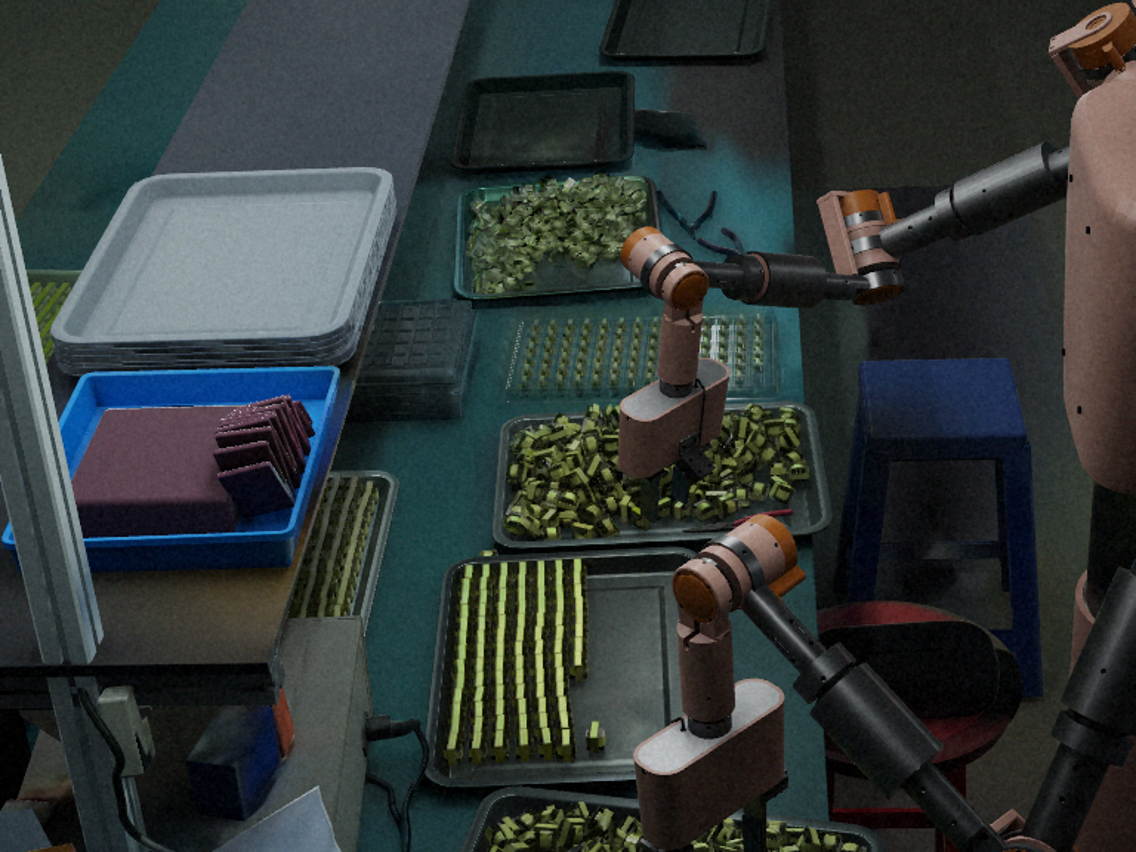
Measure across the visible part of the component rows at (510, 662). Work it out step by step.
Physical size: about 12.4 cm
Edges: (452, 657), (567, 668)
Size in the image = sqrt((567 - 452)^2 + (668 - 657)^2) = 116 px
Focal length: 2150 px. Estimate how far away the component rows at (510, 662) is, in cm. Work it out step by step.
Distance = focal length * physical size / size in the image = 2150 * 12.4 / 116 = 229.8 cm
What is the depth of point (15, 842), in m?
1.801
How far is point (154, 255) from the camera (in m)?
2.234
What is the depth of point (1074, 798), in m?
1.628
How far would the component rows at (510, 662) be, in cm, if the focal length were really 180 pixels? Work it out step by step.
Distance = focal length * physical size / size in the image = 180 * 12.4 / 116 = 19.2 cm
